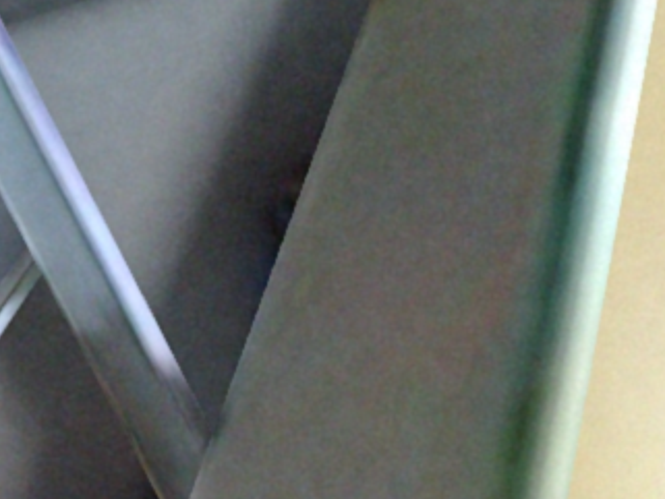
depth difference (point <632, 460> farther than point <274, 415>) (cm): 7.1
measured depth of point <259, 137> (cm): 18.5
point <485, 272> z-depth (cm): 7.2
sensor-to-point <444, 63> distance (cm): 9.8
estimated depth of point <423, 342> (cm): 7.5
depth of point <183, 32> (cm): 17.3
